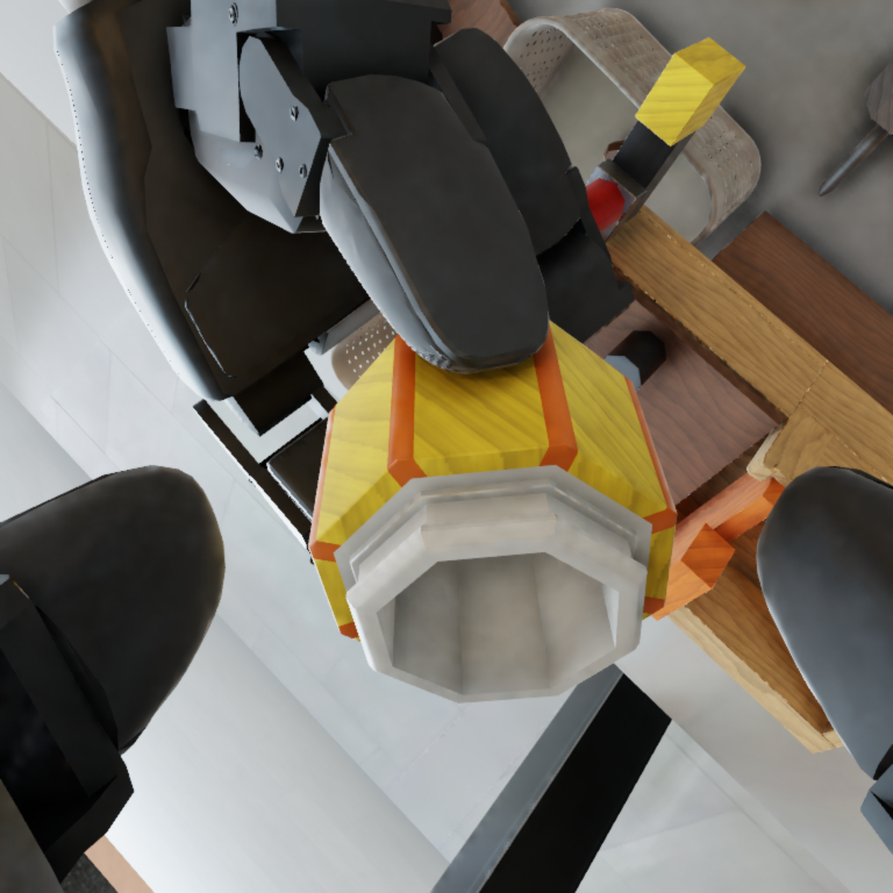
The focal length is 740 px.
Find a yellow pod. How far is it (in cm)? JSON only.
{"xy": [459, 544], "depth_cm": 8.1}
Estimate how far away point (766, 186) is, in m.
0.297
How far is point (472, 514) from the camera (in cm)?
8.4
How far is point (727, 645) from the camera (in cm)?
25.9
